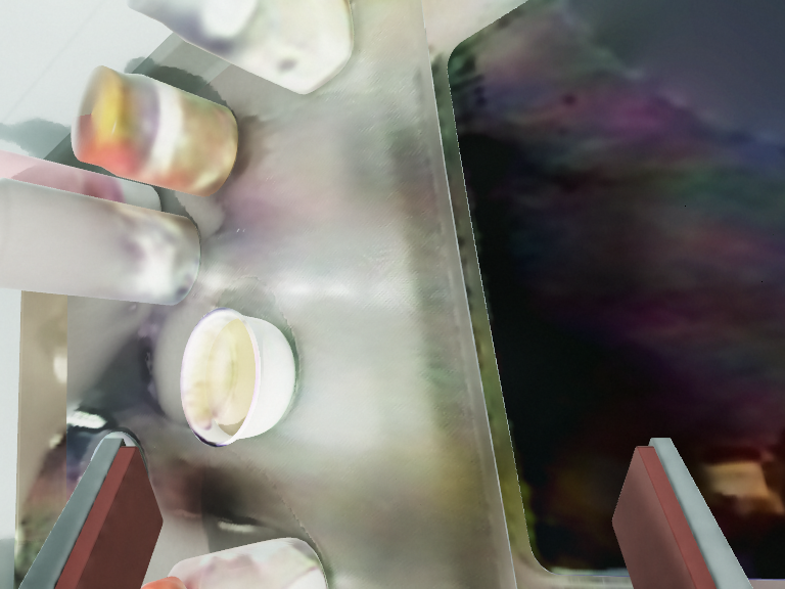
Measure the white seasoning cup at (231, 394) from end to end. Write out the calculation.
Real size ≈ 11.0 cm
Endpoints: (214, 446), (257, 318)
Size in the image = sqrt((257 - 214)^2 + (446 - 318)^2) = 135 px
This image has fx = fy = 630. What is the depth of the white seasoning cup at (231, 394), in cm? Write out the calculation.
Distance from the camera = focal length * real size / size in the image = 630 * 11.0 / 135 = 51.3 cm
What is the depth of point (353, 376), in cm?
49.6
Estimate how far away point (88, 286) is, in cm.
59.4
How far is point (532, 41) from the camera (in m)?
0.40
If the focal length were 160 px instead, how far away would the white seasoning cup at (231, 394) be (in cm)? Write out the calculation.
Distance from the camera = focal length * real size / size in the image = 160 * 11.0 / 135 = 13.0 cm
